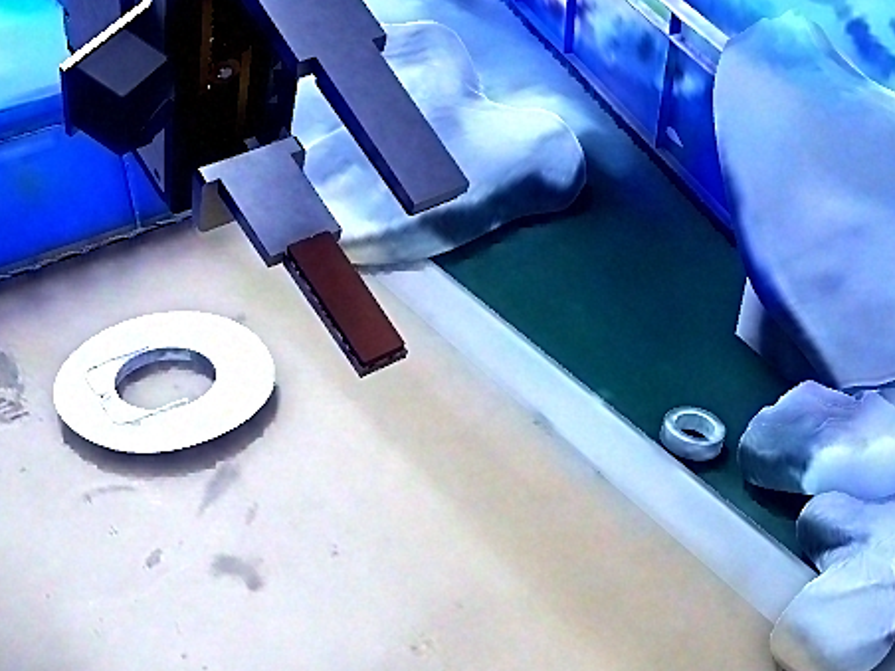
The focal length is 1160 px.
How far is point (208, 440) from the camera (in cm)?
67.2
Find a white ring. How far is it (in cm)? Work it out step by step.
Location: (228, 396)
Endpoints: (57, 408), (271, 355)
Size in the image = sqrt((271 - 57)**2 + (408 - 355)**2) = 220 px
Real size ~ 12.7 cm
Distance = focal length * real size / size in the image = 1160 * 12.7 / 220 = 67.0 cm
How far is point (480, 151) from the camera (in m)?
0.82
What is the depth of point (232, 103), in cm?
35.5
